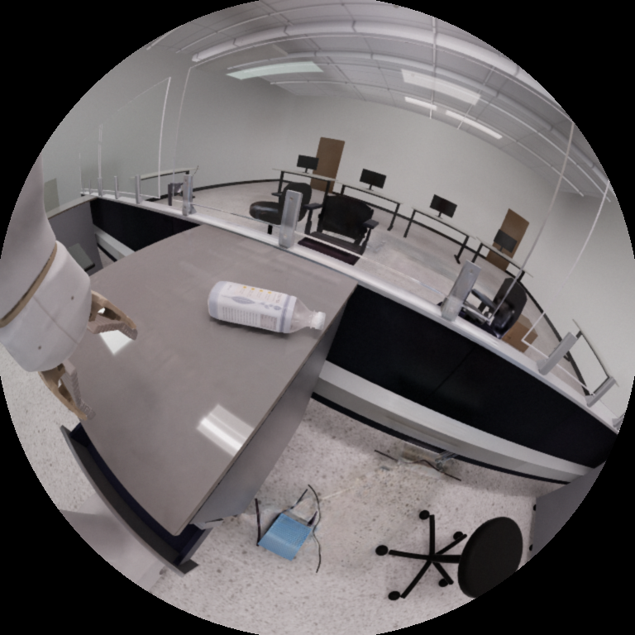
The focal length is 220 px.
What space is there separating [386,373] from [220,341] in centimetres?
59.5

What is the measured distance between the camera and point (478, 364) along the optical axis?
56.3 cm

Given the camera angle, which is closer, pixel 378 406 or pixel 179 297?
pixel 179 297

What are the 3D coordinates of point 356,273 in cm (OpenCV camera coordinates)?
(11.0, -12.4, 60.9)

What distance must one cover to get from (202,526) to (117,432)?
188 mm

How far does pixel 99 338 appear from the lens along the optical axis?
10.39 inches

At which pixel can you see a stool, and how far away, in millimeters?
(422,514), 708 millimeters

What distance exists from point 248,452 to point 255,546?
841mm

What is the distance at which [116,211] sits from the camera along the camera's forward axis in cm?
105.4

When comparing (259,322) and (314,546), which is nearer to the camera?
(259,322)

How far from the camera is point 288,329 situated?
1.196 ft

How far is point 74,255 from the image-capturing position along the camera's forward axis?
0.603m

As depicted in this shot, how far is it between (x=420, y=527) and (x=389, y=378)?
89.3 centimetres

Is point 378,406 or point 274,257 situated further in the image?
point 378,406

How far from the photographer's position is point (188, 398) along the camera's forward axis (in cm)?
25.1

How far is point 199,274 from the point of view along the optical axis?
0.466 metres

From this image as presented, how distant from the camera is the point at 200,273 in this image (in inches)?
18.55

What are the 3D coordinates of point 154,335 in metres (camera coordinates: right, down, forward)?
(-0.281, 0.031, 0.310)

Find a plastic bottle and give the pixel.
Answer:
(229, 307)

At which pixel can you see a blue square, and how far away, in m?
(281, 531), 0.600 m
